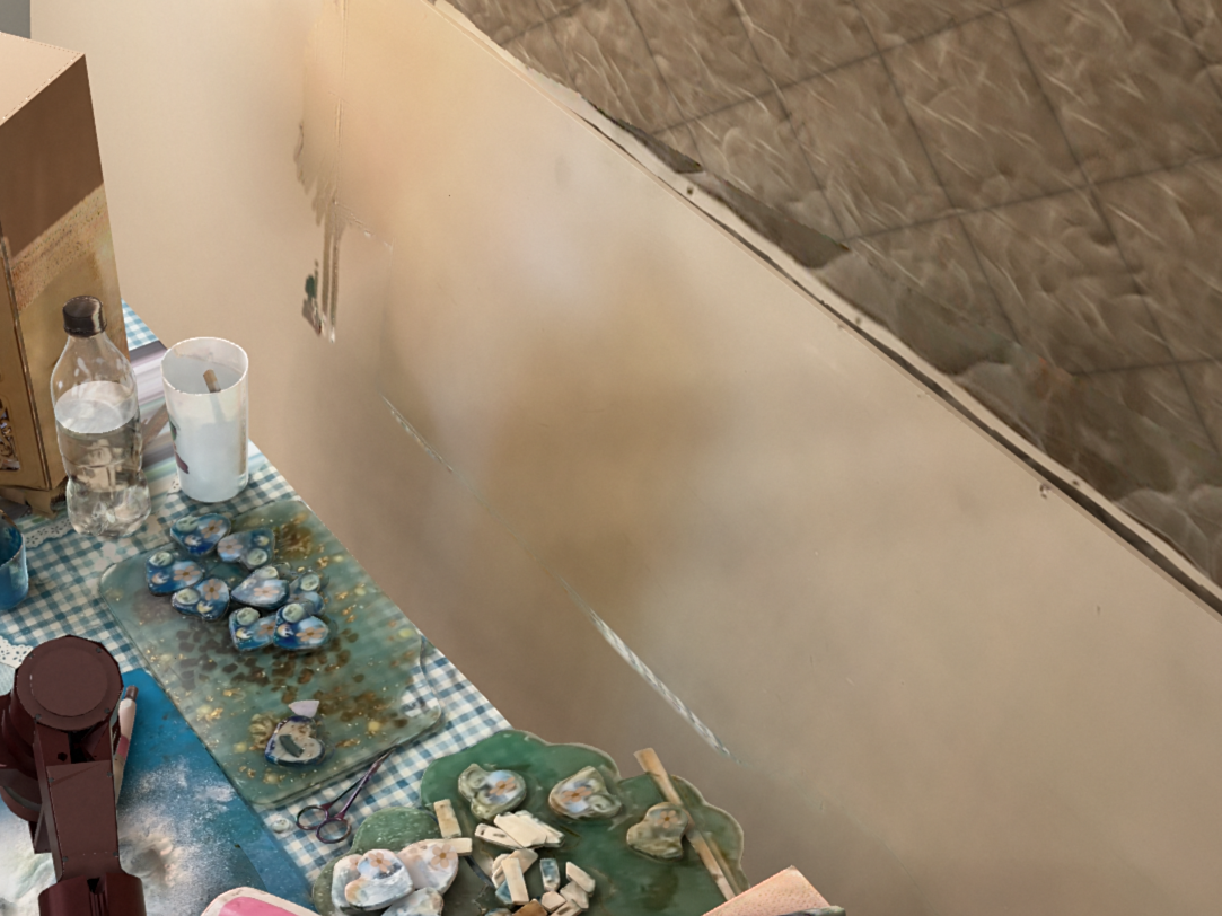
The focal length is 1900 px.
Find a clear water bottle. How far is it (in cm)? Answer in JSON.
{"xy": [105, 456], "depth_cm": 161.5}
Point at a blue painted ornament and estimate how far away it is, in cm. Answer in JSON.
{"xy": [182, 574], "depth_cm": 164.8}
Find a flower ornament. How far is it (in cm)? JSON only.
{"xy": [590, 799], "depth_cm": 147.8}
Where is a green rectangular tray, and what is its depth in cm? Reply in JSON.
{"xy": [383, 683], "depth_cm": 157.0}
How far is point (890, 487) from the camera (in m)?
1.406
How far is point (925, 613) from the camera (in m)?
1.411
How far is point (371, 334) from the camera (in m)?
2.011
